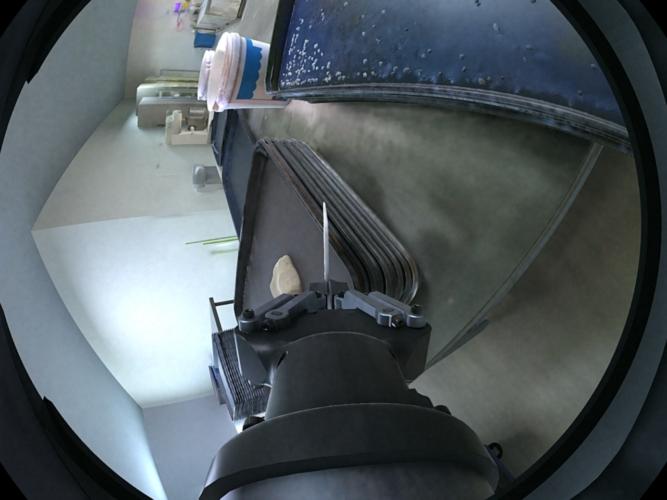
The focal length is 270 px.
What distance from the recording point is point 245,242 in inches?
26.02

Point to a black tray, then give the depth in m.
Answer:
(372, 280), 0.286 m

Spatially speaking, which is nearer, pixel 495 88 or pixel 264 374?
pixel 264 374

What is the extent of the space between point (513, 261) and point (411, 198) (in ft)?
0.52

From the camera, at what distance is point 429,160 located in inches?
12.37

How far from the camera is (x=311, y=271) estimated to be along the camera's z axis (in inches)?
16.12

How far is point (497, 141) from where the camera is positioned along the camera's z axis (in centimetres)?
23.4

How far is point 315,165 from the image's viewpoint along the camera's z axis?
43.9 centimetres

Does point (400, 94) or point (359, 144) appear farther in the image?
point (359, 144)

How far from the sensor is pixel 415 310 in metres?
0.12

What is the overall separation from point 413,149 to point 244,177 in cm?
80.1

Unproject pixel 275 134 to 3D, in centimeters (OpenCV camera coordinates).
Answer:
(-16.0, -32.1, 69.7)

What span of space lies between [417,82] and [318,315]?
0.708 feet

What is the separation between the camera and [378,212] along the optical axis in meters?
0.41

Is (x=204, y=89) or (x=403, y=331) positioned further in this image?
(x=204, y=89)

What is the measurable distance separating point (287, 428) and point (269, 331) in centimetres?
7.8

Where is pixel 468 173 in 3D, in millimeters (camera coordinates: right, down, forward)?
(152, -86, 271)

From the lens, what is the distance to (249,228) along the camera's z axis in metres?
0.64

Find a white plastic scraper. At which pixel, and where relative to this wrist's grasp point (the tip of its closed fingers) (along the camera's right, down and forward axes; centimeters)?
(325,225), offset (0.0, -4.6, -2.6)
